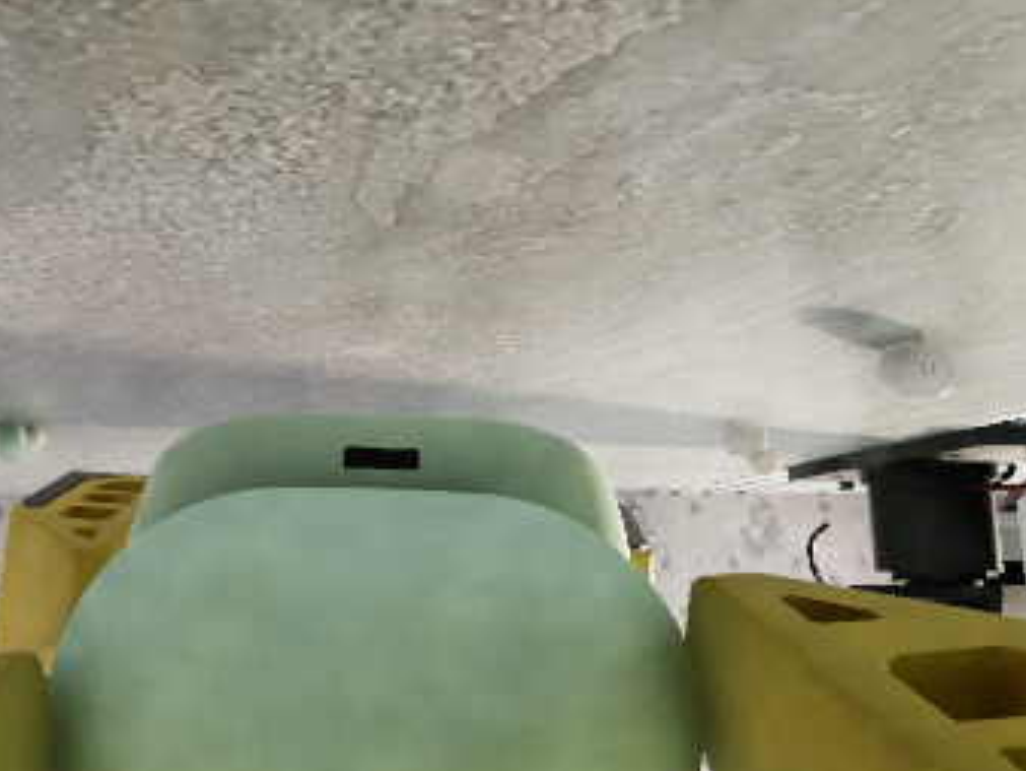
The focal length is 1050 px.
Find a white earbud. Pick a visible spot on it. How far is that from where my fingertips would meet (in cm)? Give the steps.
Where the fingertips would meet: pixel (371, 660), depth ≈ 9.5 cm
White earbud: pixel (930, 382), depth ≈ 29.3 cm
Forward = object depth − fingertip depth = 29.3 − 9.5 = 19.8 cm
Right of the fingertips ≈ 15.5 cm
Down from the fingertips ≈ -2.4 cm
Straight-line distance = √(forward² + right² + down²) = √(19.8² + 15.5² + (-2.4)²) = 25.3 cm
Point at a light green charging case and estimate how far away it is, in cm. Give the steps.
Pixel: (409, 577)
Edges: (49, 682), (696, 682)
Apparent span = 696 − 49 = 647 px
Real span ≈ 5.8 cm
Depth = focal length × real span / apparent span = 1050 × 5.8 / 647 = 9.4 cm
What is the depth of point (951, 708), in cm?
7.5
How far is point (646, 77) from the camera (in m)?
0.136
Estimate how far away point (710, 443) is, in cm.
53.6
